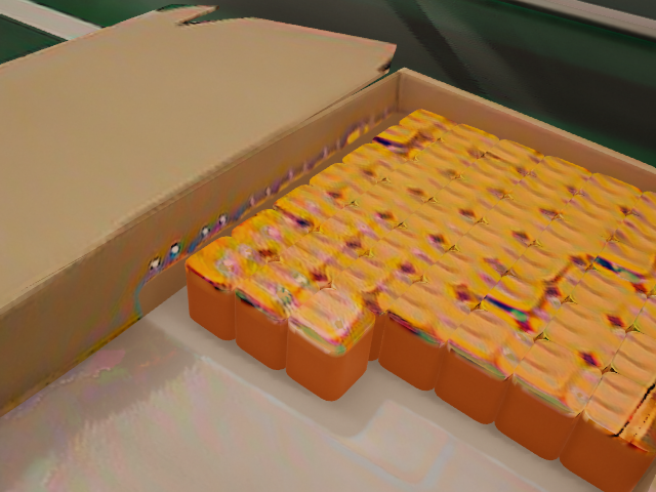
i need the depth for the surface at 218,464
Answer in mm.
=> approximately 266 mm
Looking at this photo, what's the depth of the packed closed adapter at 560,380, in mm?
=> approximately 270 mm
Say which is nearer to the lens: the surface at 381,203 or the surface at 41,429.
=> the surface at 41,429
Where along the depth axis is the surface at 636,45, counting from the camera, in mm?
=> approximately 748 mm
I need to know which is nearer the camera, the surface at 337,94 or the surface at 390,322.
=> the surface at 390,322
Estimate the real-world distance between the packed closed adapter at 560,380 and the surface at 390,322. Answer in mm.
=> approximately 74 mm
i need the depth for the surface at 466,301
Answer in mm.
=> approximately 302 mm
